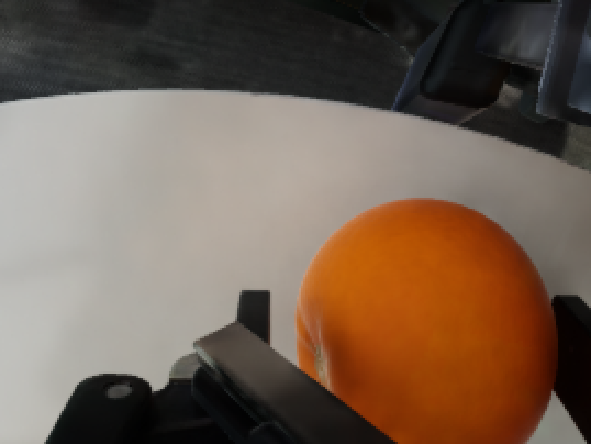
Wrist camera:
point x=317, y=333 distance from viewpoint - 158 mm
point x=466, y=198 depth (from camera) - 200 mm
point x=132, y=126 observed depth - 190 mm
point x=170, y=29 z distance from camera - 931 mm
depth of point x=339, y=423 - 90 mm
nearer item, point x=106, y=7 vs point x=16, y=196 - Point x=16, y=196
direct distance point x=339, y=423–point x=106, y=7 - 939 mm
